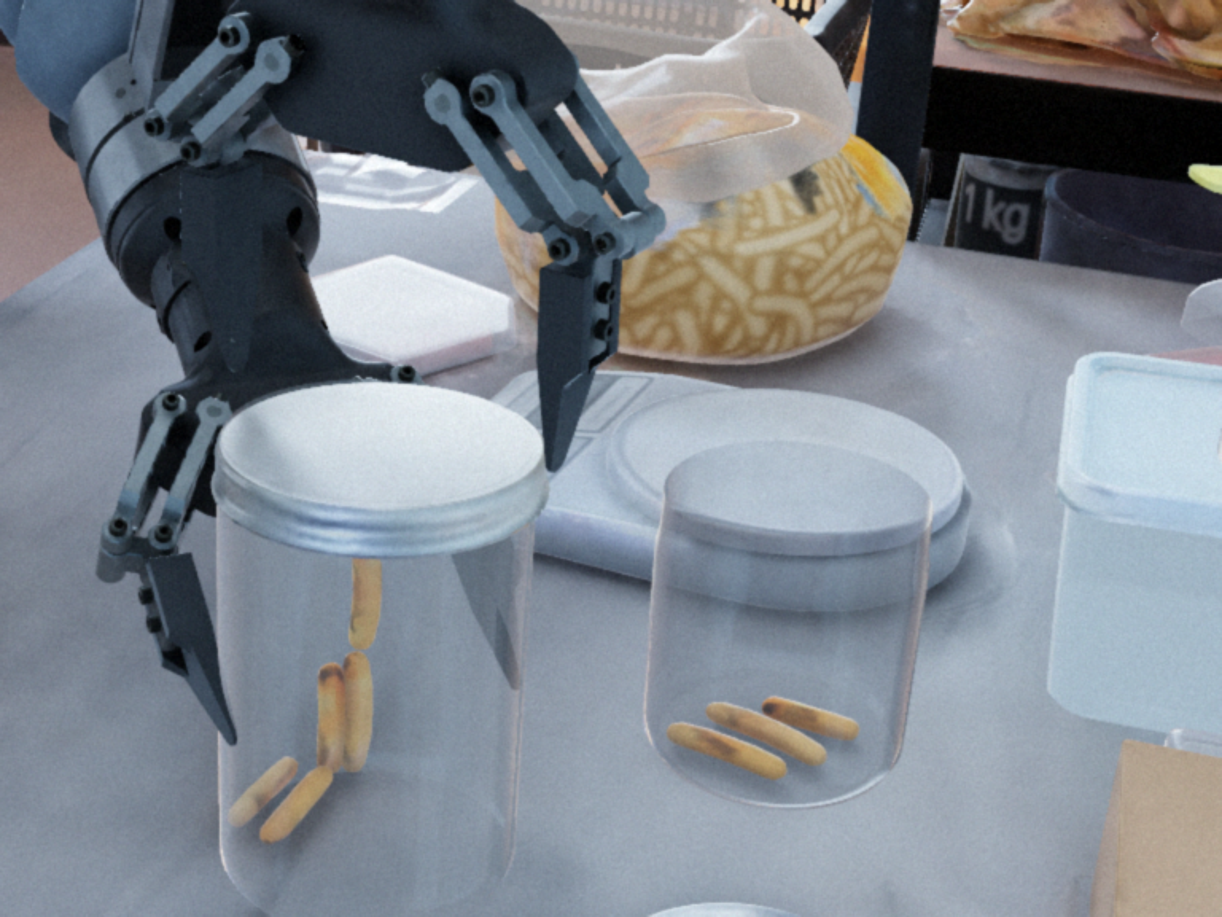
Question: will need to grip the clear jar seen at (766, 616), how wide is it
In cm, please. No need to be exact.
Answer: Roughly 9 centimeters.

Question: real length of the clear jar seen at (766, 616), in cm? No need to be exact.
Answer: Roughly 13 centimeters.

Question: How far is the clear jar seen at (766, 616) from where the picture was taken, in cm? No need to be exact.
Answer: Roughly 62 centimeters.

